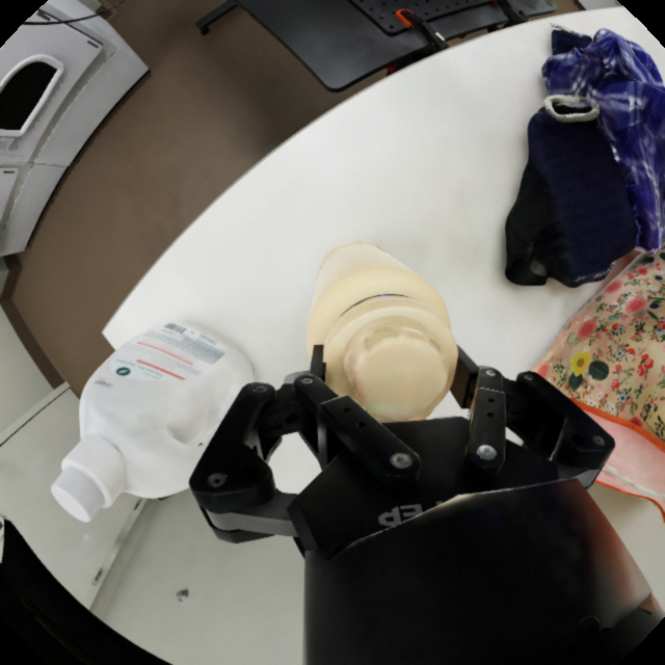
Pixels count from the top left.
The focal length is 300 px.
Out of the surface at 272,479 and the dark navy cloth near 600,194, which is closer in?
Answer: the surface at 272,479
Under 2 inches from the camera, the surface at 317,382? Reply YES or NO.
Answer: NO
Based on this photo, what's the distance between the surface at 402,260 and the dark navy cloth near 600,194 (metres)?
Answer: 0.286 metres
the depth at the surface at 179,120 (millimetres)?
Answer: 1046 millimetres
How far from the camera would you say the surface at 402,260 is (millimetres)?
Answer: 379 millimetres
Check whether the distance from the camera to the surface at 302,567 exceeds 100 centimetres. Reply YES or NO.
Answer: NO
